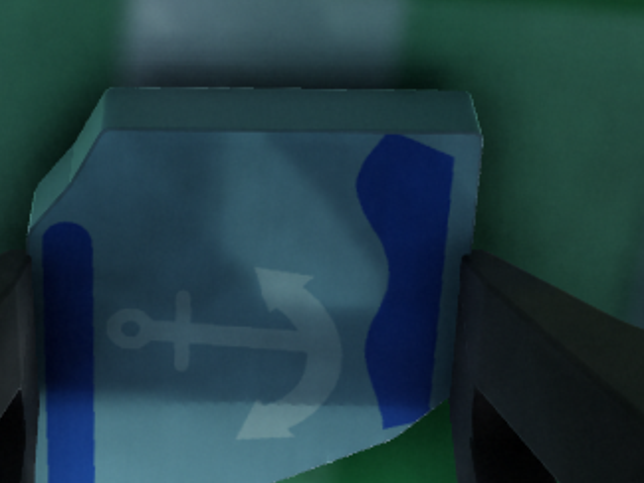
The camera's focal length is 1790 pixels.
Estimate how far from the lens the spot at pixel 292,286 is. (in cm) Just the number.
16.0
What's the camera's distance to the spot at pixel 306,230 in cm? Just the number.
15.7
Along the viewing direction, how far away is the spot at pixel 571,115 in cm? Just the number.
16.4
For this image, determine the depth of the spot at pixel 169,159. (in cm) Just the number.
15.2
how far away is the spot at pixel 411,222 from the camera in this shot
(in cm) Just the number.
15.7
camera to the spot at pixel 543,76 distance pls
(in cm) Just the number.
16.2
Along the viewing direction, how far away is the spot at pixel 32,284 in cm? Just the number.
15.8
